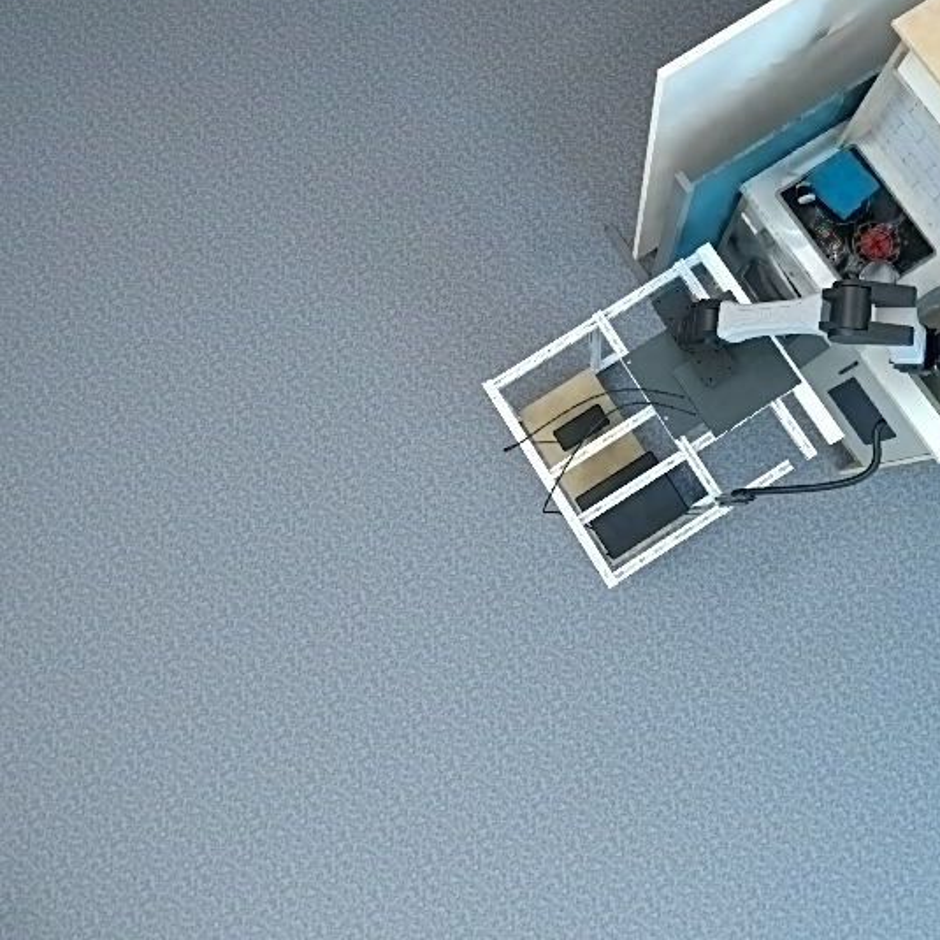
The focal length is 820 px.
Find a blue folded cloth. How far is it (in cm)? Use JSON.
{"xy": [833, 185], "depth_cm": 160.5}
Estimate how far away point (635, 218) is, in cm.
229.4
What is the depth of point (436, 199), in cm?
232.9
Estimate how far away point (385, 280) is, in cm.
229.5
